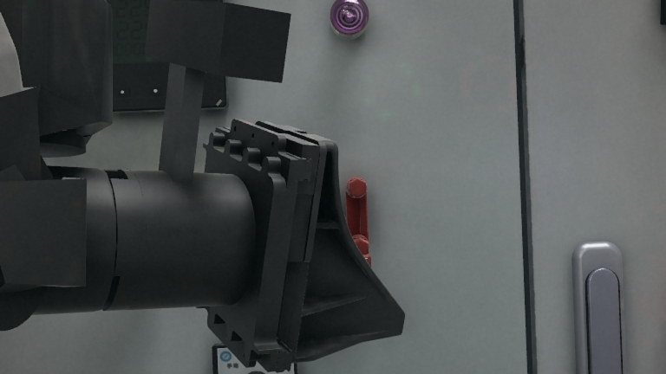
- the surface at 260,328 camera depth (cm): 30.2
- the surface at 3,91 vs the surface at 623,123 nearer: surface at 3,91
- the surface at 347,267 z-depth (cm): 35.4
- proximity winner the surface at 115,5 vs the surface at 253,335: surface at 253,335
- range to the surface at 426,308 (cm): 45.2
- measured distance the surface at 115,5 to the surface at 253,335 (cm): 23.5
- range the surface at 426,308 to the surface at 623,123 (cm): 16.3
